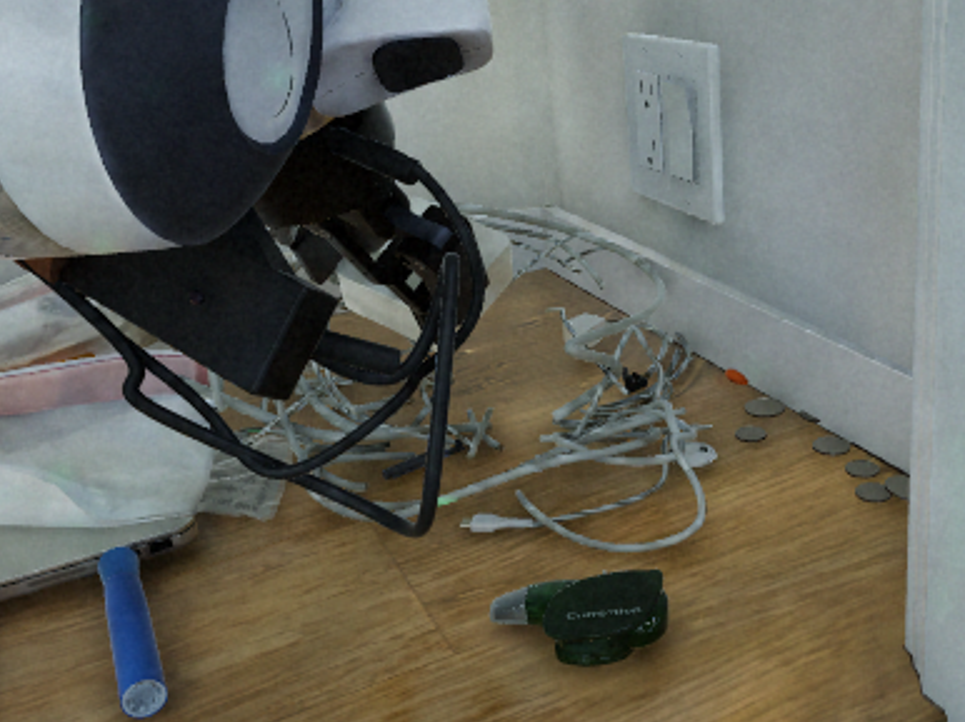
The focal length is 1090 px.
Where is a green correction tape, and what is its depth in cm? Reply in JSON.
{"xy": [626, 603], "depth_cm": 45.9}
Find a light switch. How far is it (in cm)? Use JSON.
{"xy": [678, 113], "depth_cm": 70.5}
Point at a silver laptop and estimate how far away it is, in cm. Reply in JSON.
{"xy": [1, 560], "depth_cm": 53.4}
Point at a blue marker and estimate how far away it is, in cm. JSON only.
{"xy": [136, 698], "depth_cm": 44.7}
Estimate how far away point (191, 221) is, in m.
0.266
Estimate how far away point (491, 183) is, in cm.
93.2
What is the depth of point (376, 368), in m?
0.376
